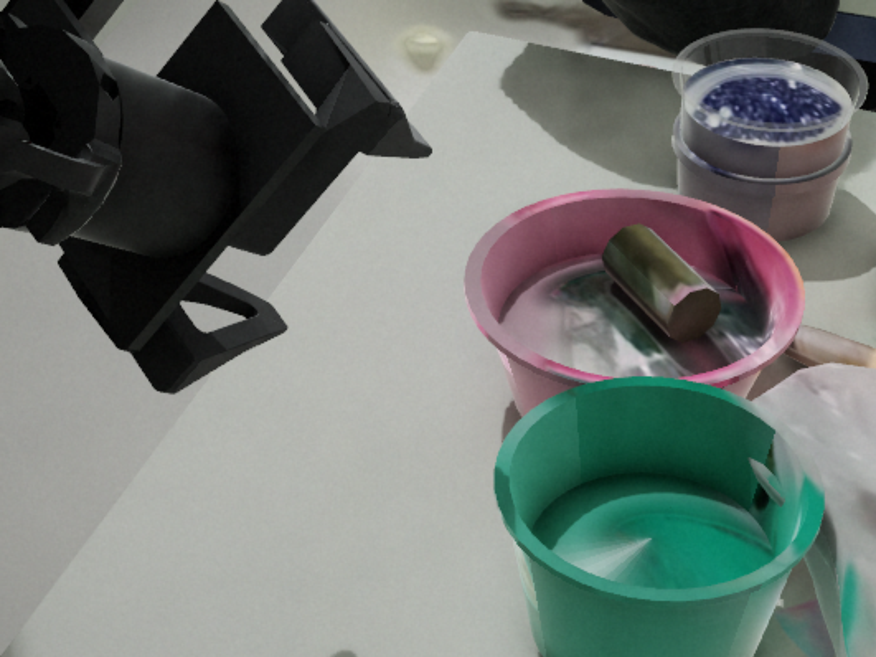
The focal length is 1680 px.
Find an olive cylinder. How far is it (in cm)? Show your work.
Location: (688, 296)
Edge pixels: (613, 235), (708, 329)
Size in the image = sqrt((708 - 613)^2 + (329 - 235)^2) = 134 px
Actual size ≈ 6.5 cm
Depth = focal length * actual size / size in the image = 1680 * 6.5 / 134 = 81.5 cm
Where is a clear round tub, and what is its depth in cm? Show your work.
Location: (761, 139)
Edge pixels: (681, 103), (862, 103)
Size in the image = 862 - 681 = 181 px
Actual size ≈ 9.5 cm
Depth = focal length * actual size / size in the image = 1680 * 9.5 / 181 = 88.2 cm
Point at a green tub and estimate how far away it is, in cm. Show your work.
Location: (645, 560)
Edge pixels: (496, 455), (776, 604)
Size in the image = sqrt((776 - 496)^2 + (604 - 455)^2) = 317 px
Actual size ≈ 12.2 cm
Depth = focal length * actual size / size in the image = 1680 * 12.2 / 317 = 64.7 cm
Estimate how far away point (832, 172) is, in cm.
90.0
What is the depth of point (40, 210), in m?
0.496
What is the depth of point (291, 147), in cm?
54.0
